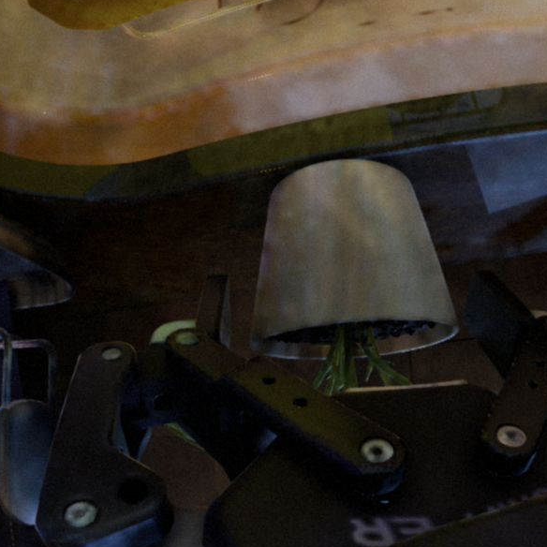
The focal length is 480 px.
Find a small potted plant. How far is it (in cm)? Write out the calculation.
Position in the image: (328, 219)
Opposite edges: (256, 287), (439, 263)
Size in the image = √((439 − 256)² + (287 − 263)²) = 185 px
Actual size ≈ 6.5 cm
Depth = focal length × actual size / size in the image = 480 × 6.5 / 185 = 16.9 cm
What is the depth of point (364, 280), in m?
0.145
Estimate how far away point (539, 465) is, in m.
0.076
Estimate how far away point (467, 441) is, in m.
0.084
